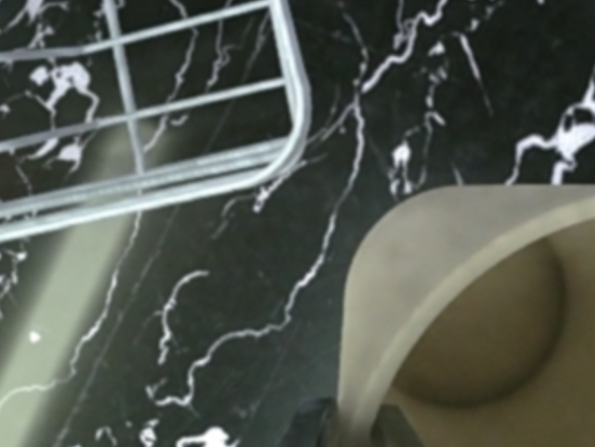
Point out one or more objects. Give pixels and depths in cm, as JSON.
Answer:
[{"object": "white wire dish rack", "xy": [290, 152], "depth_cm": 25.5}]

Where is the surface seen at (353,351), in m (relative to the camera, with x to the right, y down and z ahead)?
(0.009, 0.020, 0.156)

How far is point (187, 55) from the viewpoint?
0.38m

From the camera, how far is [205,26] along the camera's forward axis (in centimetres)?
37.9

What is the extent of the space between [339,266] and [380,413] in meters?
0.24

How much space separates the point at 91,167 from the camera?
1.281 feet

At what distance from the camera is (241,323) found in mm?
381

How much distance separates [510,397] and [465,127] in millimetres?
134

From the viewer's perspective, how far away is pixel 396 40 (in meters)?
0.36

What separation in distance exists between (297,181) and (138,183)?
6.9cm

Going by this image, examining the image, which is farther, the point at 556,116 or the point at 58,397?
the point at 58,397

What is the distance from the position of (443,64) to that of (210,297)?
127 millimetres

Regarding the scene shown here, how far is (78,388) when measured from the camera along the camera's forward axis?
39.5 centimetres

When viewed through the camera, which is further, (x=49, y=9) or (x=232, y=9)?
(x=49, y=9)

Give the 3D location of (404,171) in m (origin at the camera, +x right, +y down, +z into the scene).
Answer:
(0.040, -0.020, 0.367)

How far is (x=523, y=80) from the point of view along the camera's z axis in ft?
1.17

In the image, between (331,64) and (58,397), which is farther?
(58,397)

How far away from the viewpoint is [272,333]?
37.9 cm
